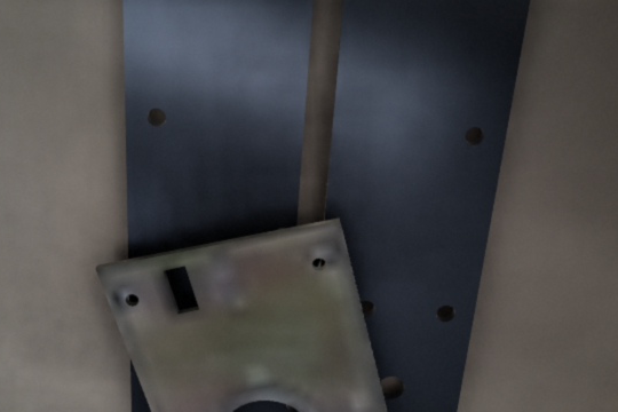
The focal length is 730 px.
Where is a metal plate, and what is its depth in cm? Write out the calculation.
Position in the image: (263, 299)
Endpoints: (131, 360), (362, 314)
Size in the image = sqrt((362 - 131)^2 + (360 - 314)^2) = 236 px
Actual size: about 4.9 cm
Depth = focal length * actual size / size in the image = 730 * 4.9 / 236 = 15.2 cm
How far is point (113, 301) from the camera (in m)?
0.15
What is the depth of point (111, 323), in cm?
16.2
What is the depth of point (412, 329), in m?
0.16
